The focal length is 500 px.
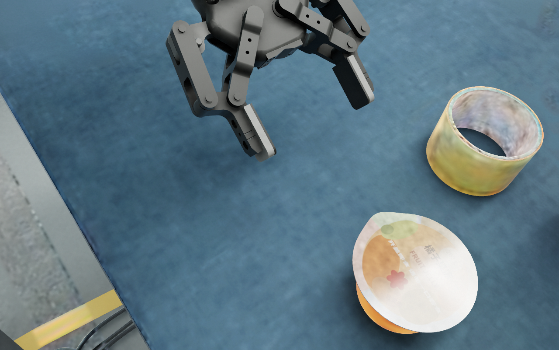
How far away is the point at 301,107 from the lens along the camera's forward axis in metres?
0.505

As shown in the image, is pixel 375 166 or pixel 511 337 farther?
pixel 375 166

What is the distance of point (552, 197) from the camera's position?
1.533ft

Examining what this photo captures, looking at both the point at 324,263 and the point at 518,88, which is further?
the point at 518,88

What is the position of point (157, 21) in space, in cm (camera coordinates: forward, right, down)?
(56.0, -13.8, -17.3)

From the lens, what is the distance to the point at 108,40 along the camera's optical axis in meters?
0.536

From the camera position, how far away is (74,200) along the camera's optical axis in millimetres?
420

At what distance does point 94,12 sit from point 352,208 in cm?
36.8

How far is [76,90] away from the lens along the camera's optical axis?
0.491m

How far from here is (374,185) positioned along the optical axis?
18.00 inches

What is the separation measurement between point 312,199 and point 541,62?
0.345 m

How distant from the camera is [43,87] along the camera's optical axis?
489 millimetres

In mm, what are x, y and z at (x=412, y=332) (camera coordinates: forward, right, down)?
(357, 96, 113)

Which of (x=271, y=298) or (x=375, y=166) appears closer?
(x=271, y=298)

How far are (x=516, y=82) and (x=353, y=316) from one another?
1.129 feet

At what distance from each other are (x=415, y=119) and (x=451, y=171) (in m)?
0.082

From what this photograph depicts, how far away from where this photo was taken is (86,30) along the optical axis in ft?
1.775
